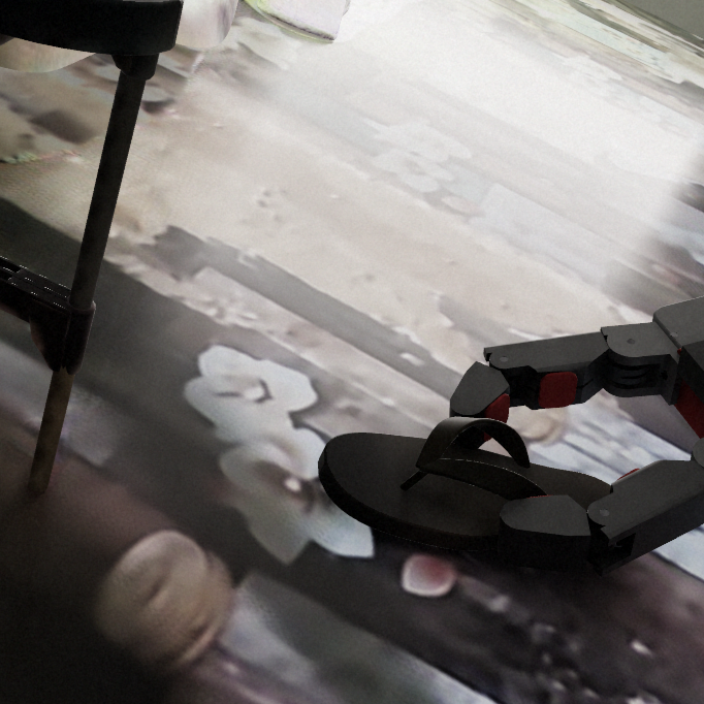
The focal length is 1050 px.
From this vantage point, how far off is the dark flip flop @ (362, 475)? 0.694 metres
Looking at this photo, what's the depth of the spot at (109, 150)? 0.476 metres
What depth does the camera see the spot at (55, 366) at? 0.544 metres
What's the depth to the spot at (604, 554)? 0.693 metres
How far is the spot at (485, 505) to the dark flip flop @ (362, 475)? 0.094 metres
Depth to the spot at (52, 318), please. 0.524 metres
